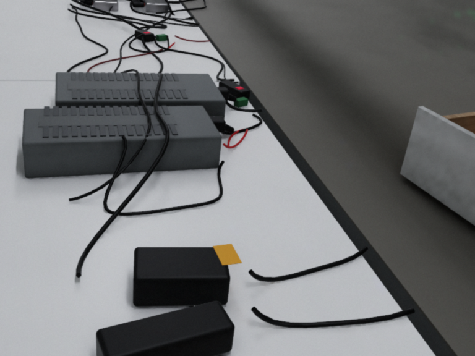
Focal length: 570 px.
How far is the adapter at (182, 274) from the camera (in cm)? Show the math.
True size ~ 8.3 cm
Endpoints: (133, 276), (229, 274)
Apparent size = sqrt((229 - 133)**2 + (276 - 274)**2) = 96 px
Depth = focal length * true size / apparent size = 570 * 8.3 / 96 = 49.3 cm
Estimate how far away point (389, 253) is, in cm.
60.8
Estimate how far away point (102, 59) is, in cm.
108.6
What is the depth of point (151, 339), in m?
0.43
